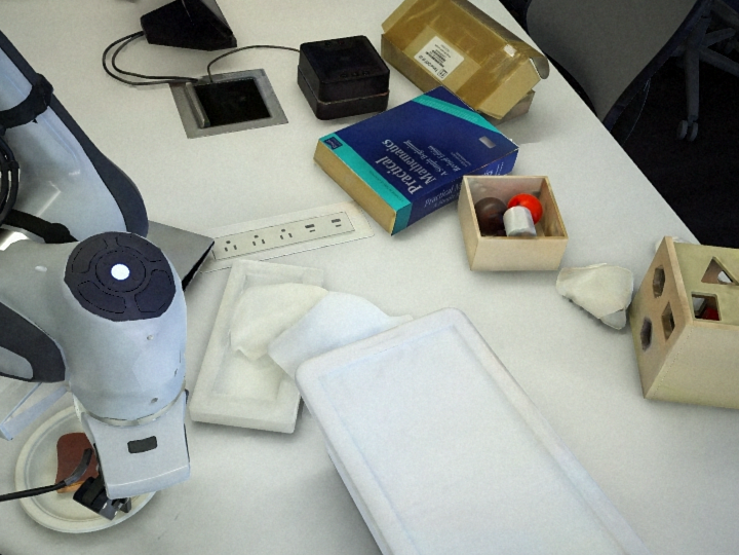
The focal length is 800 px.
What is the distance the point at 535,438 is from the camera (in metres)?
0.755

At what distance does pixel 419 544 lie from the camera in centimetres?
67.9

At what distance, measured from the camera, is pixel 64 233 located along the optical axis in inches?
22.70

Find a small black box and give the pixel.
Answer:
(353, 63)

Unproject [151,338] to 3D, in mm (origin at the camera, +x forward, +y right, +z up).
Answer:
(535, -146, -41)

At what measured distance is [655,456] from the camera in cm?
89.3

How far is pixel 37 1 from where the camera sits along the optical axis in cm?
143.8

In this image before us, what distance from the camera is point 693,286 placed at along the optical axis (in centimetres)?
89.3

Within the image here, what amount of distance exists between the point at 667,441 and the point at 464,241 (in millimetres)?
369

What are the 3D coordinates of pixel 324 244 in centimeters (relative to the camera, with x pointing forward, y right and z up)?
(107.8, -6.0, 4.5)

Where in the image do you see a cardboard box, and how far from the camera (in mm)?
(422, 50), 1314 mm

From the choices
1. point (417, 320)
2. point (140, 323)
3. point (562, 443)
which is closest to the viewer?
point (140, 323)

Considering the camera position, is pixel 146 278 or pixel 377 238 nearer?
pixel 146 278

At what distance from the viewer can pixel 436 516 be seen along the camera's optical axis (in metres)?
0.697

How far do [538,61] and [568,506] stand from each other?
0.759 metres

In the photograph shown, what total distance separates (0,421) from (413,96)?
2.924 feet

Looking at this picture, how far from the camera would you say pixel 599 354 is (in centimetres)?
98.7

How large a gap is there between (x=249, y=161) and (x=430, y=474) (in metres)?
0.623

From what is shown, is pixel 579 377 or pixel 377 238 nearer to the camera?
pixel 579 377

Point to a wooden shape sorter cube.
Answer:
(665, 315)

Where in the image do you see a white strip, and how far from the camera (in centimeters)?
[296,234], 108.6 centimeters
